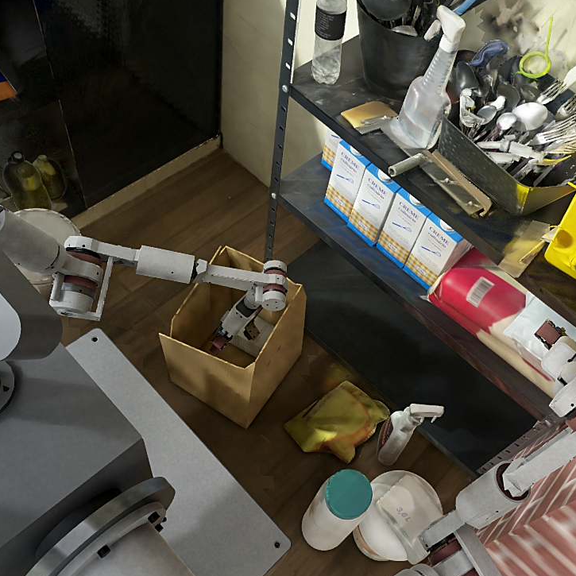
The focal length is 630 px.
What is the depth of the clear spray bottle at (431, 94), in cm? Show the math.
True span ≈ 7.5 cm
Edges: (410, 86), (450, 101)
Span in the image = √((450 − 410)² + (101 − 86)²) = 43 px
Depth = focal length × true span ÷ span in the image = 630 × 7.5 ÷ 43 = 109.9 cm
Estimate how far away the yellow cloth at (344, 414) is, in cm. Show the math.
True span ≈ 21.4 cm
Edges: (308, 451), (366, 394)
Span in the image = √((366 − 308)² + (451 − 394)²) = 81 px
Depth = focal length × true span ÷ span in the image = 630 × 21.4 ÷ 81 = 166.4 cm
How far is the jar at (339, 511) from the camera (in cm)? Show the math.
True span ≈ 10.4 cm
Edges: (315, 495), (358, 524)
Span in the image = √((358 − 315)² + (524 − 495)²) = 52 px
Depth = focal length × true span ÷ span in the image = 630 × 10.4 ÷ 52 = 126.0 cm
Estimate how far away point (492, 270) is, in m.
1.261
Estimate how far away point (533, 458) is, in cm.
71.6
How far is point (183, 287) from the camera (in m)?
1.747
